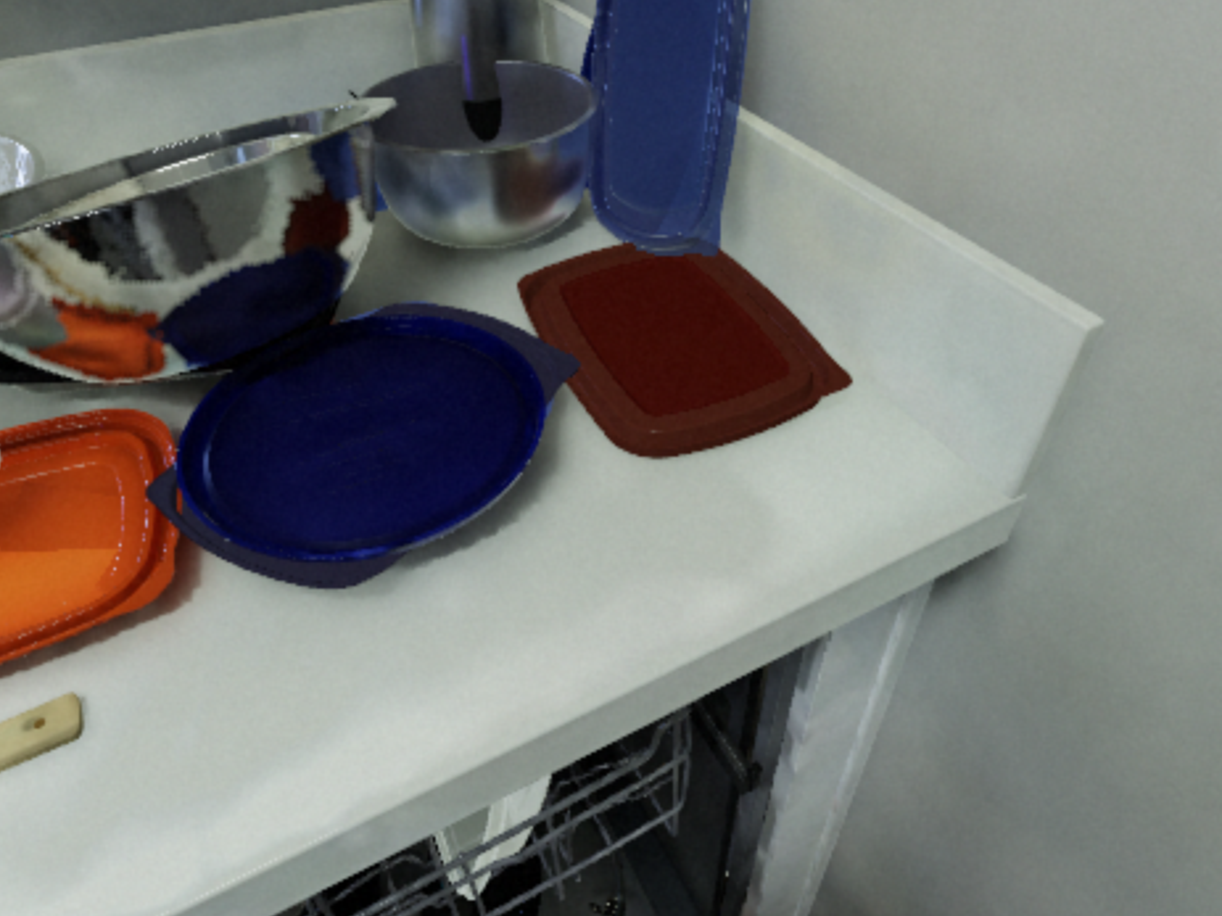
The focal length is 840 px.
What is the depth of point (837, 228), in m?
0.49
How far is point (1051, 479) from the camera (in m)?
0.42
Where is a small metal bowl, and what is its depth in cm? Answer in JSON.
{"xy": [434, 175], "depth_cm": 57.0}
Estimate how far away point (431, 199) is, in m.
0.58
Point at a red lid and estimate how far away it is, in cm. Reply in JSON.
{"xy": [642, 333], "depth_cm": 53.0}
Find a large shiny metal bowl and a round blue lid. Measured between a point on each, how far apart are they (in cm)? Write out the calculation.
Large shiny metal bowl: at (252, 236), depth ≈ 39.8 cm
Round blue lid: at (281, 484), depth ≈ 41.3 cm
Gap across the image ≈ 11.9 cm
Depth gap = 41.3 - 39.8 = 1.5 cm
Total distance = sqrt(gap across the image^2 + depth gap^2) = sqrt(11.9^2 + 1.5^2) = 12.0 cm
